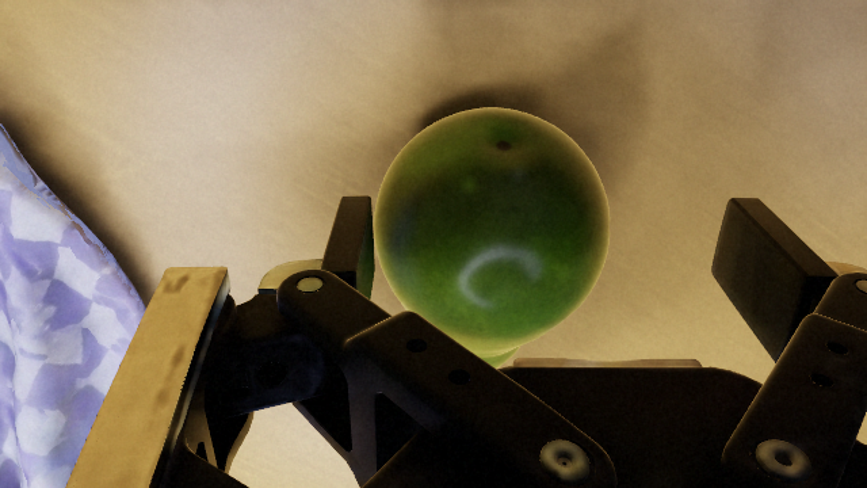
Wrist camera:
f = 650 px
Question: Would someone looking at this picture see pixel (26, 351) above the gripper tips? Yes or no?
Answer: no

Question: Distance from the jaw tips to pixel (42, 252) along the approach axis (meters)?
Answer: approx. 0.023 m

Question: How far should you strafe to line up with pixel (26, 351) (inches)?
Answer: left 6.2 in

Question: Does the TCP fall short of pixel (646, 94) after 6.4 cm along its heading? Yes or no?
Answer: no

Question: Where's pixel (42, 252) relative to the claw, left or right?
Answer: left

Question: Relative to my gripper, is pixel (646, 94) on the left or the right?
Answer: right

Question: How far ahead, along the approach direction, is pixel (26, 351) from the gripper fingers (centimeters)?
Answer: approx. 0.7 cm

